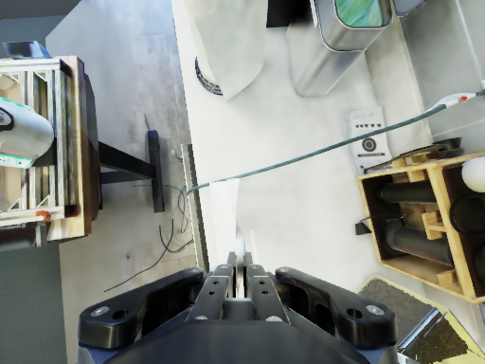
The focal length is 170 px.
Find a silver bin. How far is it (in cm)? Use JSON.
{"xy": [311, 64], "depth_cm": 41.9}
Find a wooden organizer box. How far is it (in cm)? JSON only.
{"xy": [467, 284], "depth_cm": 30.2}
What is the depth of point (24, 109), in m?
0.471
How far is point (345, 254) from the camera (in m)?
0.482
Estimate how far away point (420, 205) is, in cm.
44.1
